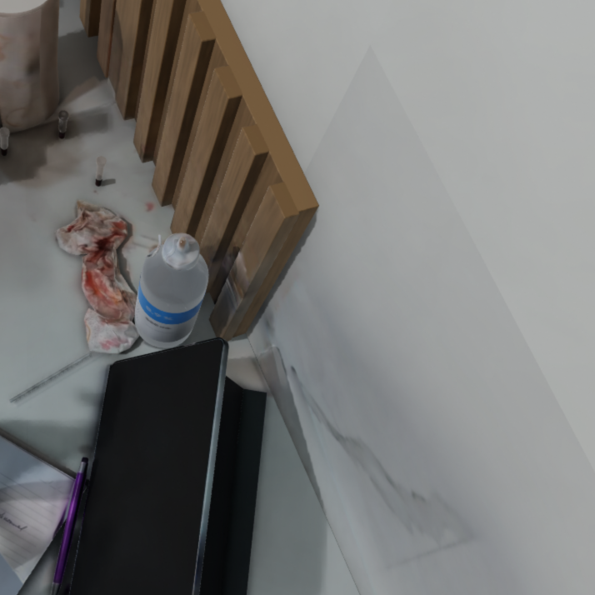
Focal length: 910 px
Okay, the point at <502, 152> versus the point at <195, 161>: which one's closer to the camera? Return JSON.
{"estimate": "point at <502, 152>"}
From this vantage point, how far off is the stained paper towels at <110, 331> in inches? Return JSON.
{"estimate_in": 39.8}
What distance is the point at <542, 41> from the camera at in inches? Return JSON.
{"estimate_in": 19.0}
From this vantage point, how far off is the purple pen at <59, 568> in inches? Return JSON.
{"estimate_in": 35.9}
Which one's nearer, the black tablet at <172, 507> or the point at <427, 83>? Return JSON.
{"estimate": "point at <427, 83>"}
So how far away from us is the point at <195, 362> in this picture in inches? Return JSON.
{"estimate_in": 36.3}
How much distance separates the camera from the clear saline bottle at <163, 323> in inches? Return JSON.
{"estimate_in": 37.9}
